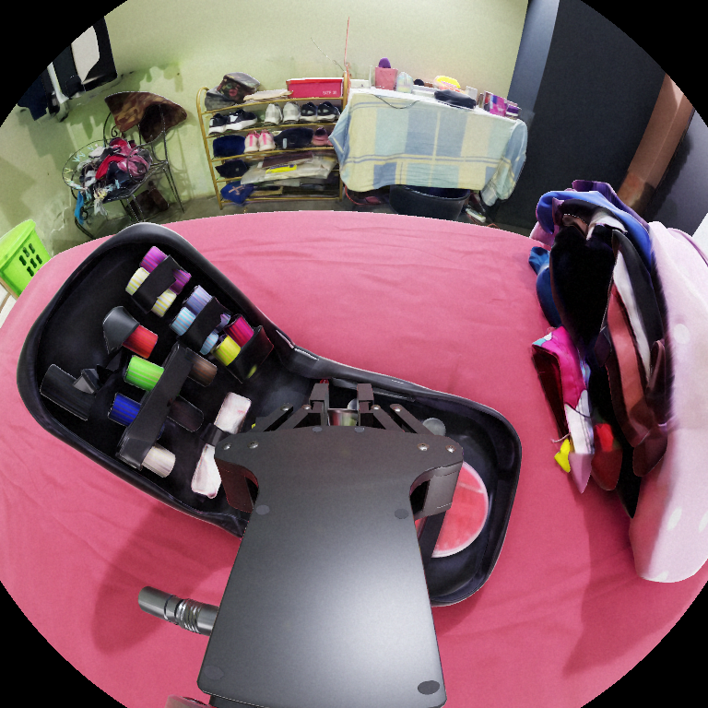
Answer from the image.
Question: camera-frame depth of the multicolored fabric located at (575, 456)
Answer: about 0.142 m

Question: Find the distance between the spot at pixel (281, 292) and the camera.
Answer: about 0.226 m

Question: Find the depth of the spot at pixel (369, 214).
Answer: about 0.291 m

